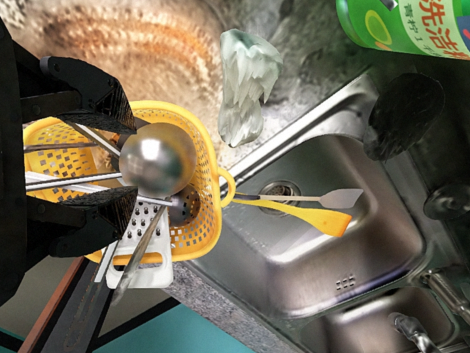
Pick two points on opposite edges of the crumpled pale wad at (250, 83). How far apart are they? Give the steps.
True size ≈ 13.0 cm
Opposite edges: (248, 142), (252, 34)
Apparent size = √((252 − 248)² + (142 − 34)²) = 108 px
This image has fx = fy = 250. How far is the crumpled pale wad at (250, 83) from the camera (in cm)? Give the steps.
Depth = focal length × true size / apparent size = 250 × 13.0 / 108 = 30.1 cm
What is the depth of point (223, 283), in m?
0.52
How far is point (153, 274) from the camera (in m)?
0.36
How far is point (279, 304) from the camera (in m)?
0.61
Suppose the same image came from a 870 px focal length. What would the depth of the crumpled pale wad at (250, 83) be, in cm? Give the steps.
Depth = focal length × true size / apparent size = 870 × 13.0 / 108 = 104.7 cm
